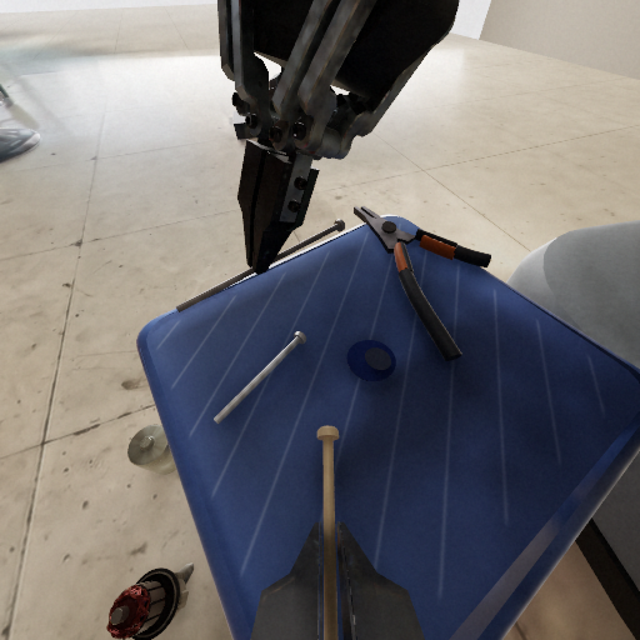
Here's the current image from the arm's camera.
<question>Where along the depth axis is the long tan fastener seen at (329, 525), counting from the camera, in mm? Digits only.</question>
<answer>86</answer>
<question>Do you think the long metal fastener seen at (250, 270) or pixel (280, 96) is closer to the camera?</question>
<answer>pixel (280, 96)</answer>
<question>Tell me the distance from the camera to pixel (428, 516). Measure in mm. Digits only.</question>
<answer>118</answer>
